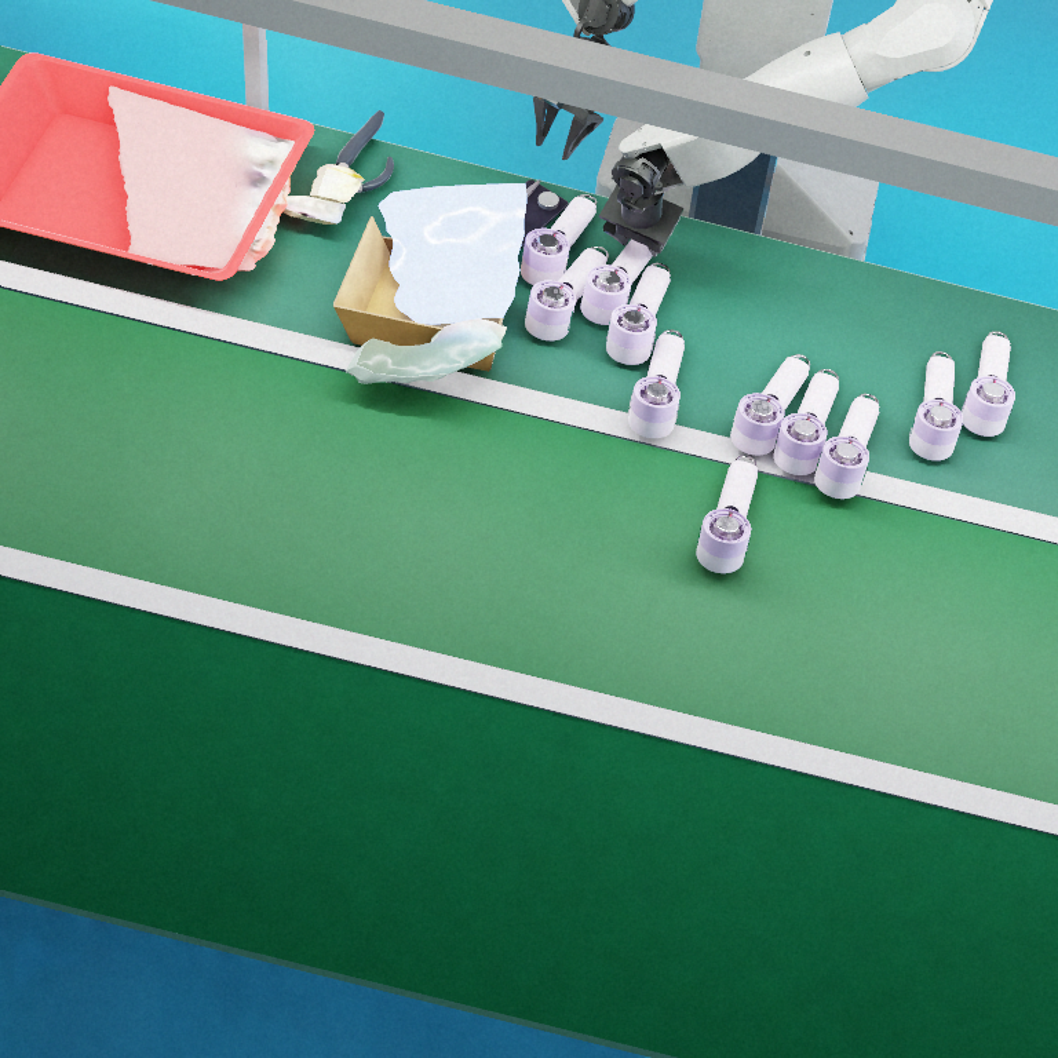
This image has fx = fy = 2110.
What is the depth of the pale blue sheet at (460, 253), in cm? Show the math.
Physical size ~ 18.5 cm
Endpoints: (389, 257), (519, 251)
Apparent size = sqrt((519 - 389)**2 + (257 - 251)**2) = 130 px
Depth = focal length * physical size / apparent size = 2110 * 18.5 / 130 = 300.3 cm
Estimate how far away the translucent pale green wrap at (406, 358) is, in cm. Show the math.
Physical size ~ 21.2 cm
Endpoints: (345, 371), (501, 340)
Apparent size = sqrt((501 - 345)**2 + (371 - 340)**2) = 159 px
Depth = focal length * physical size / apparent size = 2110 * 21.2 / 159 = 281.3 cm
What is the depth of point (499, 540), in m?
2.76
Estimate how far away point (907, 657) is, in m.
2.74
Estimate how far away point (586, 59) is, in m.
1.80
